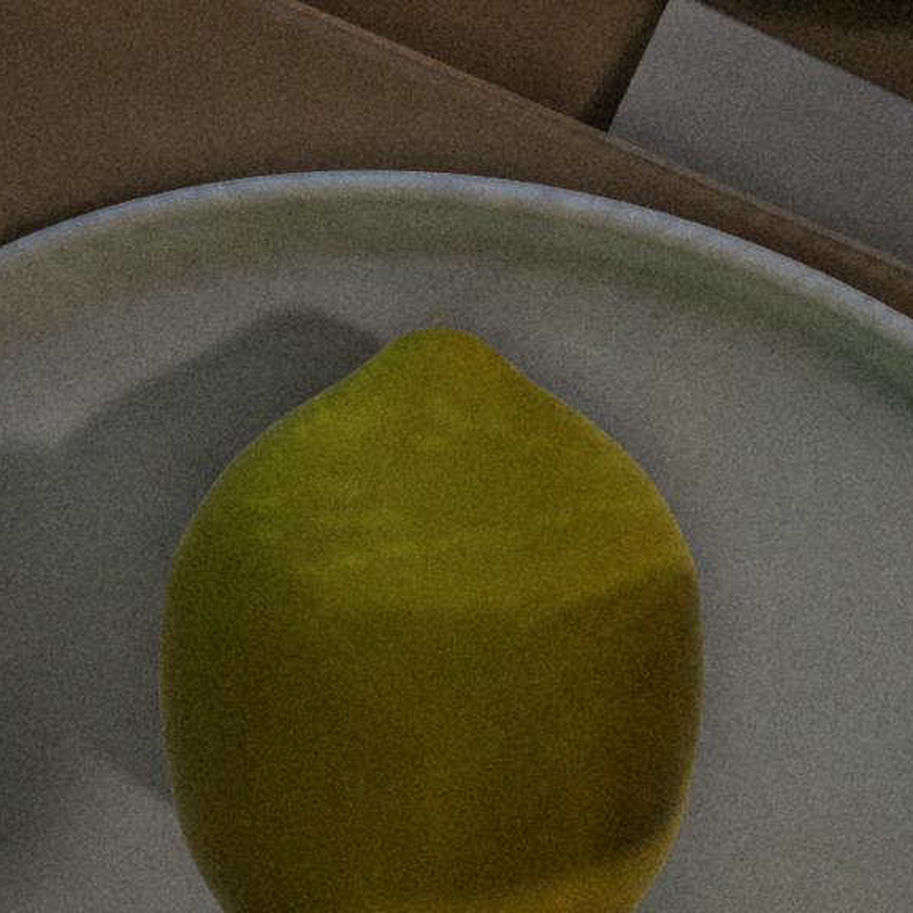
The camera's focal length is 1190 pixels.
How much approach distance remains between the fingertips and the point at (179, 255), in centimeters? About 6.3 centimeters.
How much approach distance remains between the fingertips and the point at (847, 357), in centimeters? About 5.1 centimeters.
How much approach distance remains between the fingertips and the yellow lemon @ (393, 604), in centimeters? About 0.7 centimeters.
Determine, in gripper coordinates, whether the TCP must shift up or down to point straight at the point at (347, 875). Down.
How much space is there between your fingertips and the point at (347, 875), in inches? About 0.8 inches.
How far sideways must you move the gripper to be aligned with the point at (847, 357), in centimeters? Right by 4.3 centimeters.
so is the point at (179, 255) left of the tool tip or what Yes.
